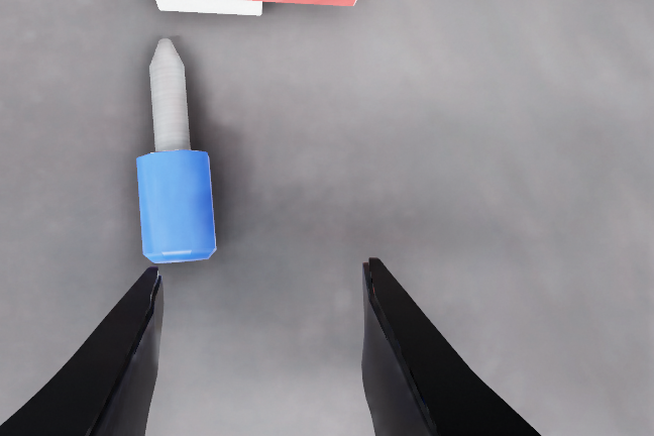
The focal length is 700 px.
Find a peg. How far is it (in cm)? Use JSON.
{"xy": [177, 190], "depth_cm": 15.3}
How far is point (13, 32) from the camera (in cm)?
16.7
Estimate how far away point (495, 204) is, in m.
0.17
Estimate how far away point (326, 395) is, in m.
0.18
